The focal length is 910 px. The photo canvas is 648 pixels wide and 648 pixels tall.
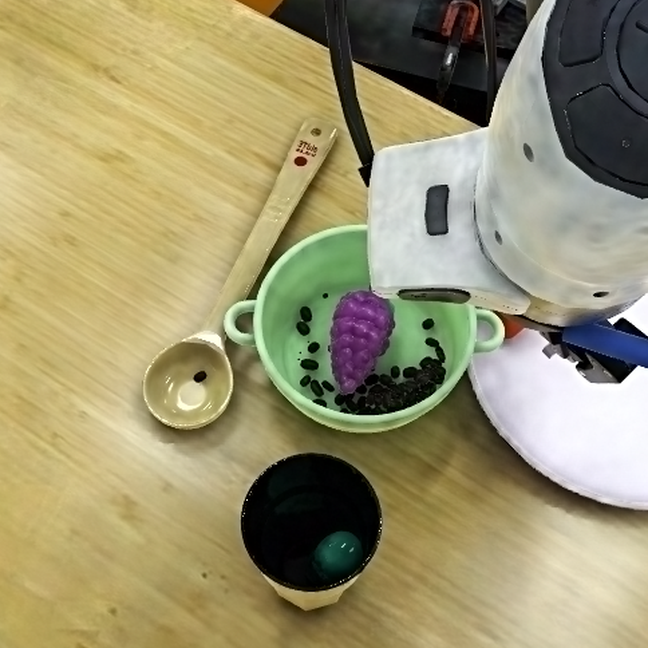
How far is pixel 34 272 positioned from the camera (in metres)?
0.709

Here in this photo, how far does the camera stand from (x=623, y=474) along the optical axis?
0.636 metres

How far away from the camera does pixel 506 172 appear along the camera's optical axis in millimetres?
280

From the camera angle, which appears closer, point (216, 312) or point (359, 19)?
point (216, 312)

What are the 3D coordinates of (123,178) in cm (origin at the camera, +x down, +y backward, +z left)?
(-11.8, -75.0, 16.3)

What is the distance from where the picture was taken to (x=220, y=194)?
74.4 centimetres

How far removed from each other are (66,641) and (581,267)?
0.445 meters

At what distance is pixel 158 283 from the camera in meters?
0.706

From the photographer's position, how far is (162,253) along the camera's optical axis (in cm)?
71.8

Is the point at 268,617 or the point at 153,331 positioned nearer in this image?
the point at 268,617

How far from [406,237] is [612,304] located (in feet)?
0.292

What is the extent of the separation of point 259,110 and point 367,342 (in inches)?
10.12

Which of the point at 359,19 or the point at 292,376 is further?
the point at 359,19

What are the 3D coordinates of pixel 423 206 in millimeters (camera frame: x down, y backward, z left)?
(-49, -382, -42)

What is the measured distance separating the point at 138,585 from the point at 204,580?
4.3 centimetres

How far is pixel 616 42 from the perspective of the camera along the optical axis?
234mm

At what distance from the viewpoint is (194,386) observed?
66.3 centimetres
